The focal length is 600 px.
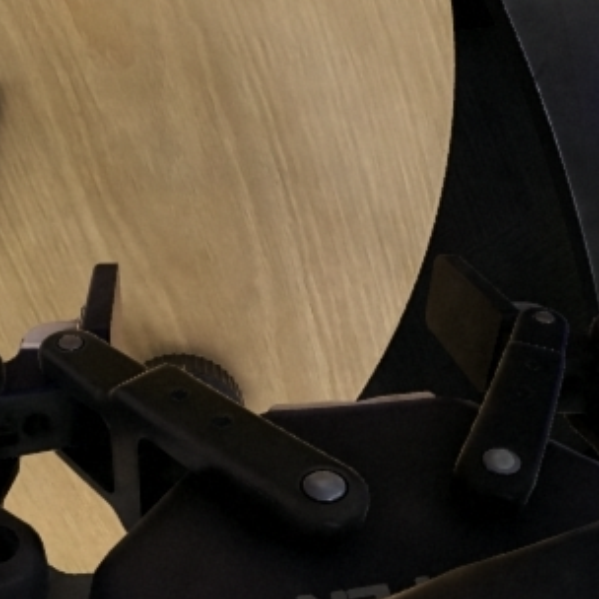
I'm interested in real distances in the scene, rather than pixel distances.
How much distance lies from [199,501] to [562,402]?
0.296ft

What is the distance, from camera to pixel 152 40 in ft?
0.792

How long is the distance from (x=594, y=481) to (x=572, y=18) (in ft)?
0.887

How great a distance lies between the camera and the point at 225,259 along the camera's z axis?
281 mm

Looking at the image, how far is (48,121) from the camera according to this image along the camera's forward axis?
0.797 feet

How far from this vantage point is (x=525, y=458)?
8.0 centimetres

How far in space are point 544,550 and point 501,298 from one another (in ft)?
0.339

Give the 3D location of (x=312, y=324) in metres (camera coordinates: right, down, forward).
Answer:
(0.007, 0.012, 0.301)

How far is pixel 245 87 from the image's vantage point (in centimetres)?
25.7

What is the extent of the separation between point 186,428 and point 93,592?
26 millimetres

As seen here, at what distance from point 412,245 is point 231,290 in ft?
0.309

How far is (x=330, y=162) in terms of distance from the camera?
10.89 inches

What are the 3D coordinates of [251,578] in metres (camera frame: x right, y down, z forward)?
(-0.004, 0.033, 0.066)

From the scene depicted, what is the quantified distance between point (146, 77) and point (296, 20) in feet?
0.244

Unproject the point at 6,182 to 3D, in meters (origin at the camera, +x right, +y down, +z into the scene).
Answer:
(-0.135, -0.053, 0.247)

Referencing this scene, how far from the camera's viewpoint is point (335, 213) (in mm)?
285

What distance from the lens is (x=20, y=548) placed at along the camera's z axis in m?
0.062

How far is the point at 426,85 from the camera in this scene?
0.275 metres
